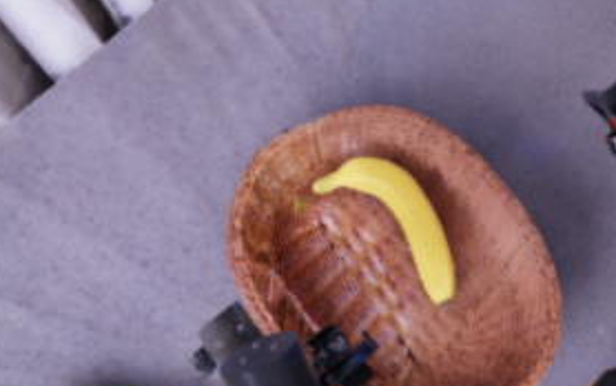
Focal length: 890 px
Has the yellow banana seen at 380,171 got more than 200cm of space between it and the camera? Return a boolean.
False
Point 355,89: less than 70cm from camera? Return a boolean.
False
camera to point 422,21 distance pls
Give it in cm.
Estimated at 108.6cm.
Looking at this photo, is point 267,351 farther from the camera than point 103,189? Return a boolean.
False
